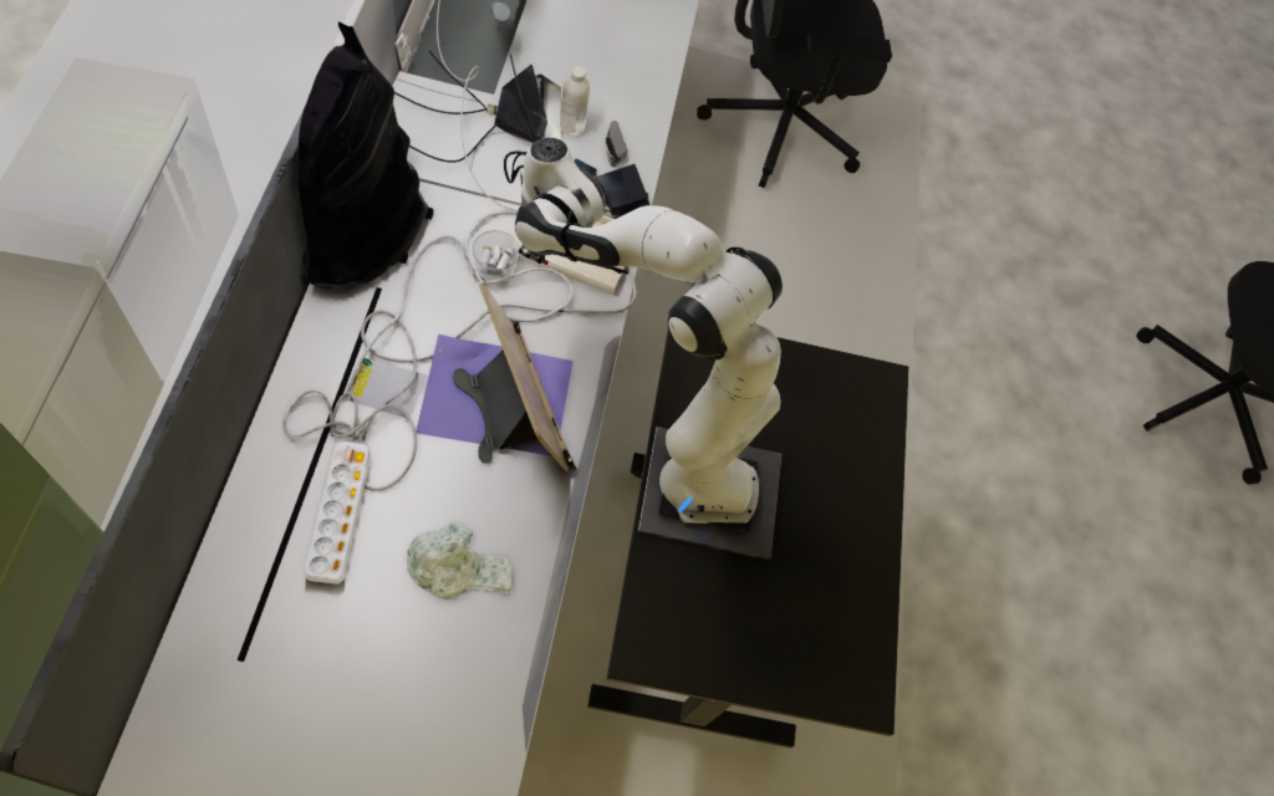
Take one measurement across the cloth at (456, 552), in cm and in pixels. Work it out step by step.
Real size ~ 15.7 cm
Endpoints: (454, 522), (461, 594)
Size in the image = sqrt((461 - 454)**2 + (594 - 522)**2) = 72 px
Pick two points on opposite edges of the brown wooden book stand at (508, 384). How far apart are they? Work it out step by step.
Real size ~ 16.3 cm
Endpoints: (472, 399), (538, 373)
Size in the image = sqrt((538 - 472)**2 + (399 - 373)**2) = 71 px
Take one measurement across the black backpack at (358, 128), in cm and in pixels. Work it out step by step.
Real size ~ 57.2 cm
Endpoints: (347, 24), (374, 278)
Size in the image = sqrt((374 - 347)**2 + (278 - 24)**2) = 255 px
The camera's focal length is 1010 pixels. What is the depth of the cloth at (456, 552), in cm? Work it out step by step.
Distance from the camera = focal length * real size / size in the image = 1010 * 15.7 / 72 = 220.2 cm
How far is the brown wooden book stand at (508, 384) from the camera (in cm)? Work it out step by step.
Distance from the camera = focal length * real size / size in the image = 1010 * 16.3 / 71 = 231.9 cm
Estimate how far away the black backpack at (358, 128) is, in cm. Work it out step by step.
Distance from the camera = focal length * real size / size in the image = 1010 * 57.2 / 255 = 226.6 cm
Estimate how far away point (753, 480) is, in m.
2.278
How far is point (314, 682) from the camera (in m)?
2.024
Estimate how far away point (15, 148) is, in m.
2.483
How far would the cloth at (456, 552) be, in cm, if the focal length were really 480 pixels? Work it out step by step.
Distance from the camera = focal length * real size / size in the image = 480 * 15.7 / 72 = 104.7 cm
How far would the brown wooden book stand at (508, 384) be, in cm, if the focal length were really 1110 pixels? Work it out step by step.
Distance from the camera = focal length * real size / size in the image = 1110 * 16.3 / 71 = 254.8 cm
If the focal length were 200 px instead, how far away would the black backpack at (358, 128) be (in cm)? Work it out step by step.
Distance from the camera = focal length * real size / size in the image = 200 * 57.2 / 255 = 44.9 cm
